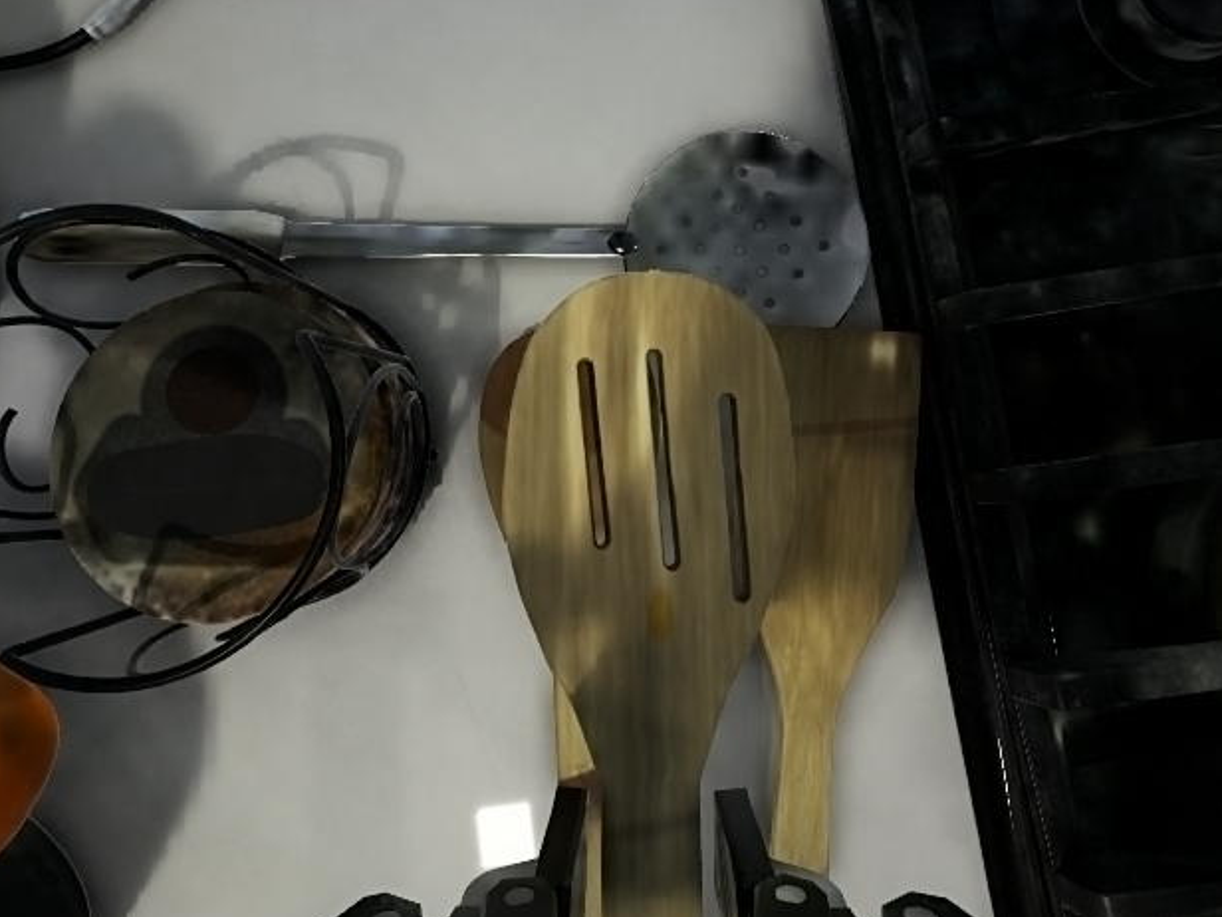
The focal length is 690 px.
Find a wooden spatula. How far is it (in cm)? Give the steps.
Pixel: (635, 669)
Edges: (528, 614), (765, 614)
Span in the image = 765 − 528 = 237 px
True span ≈ 5.1 cm
Distance = focal length × true span ÷ span in the image = 690 × 5.1 ÷ 237 = 14.8 cm
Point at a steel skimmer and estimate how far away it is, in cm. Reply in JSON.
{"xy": [659, 225], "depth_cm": 24.8}
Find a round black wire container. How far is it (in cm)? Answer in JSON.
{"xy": [340, 455], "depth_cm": 16.5}
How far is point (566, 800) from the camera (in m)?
0.14
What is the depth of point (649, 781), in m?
0.14
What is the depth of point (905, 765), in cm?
23.2
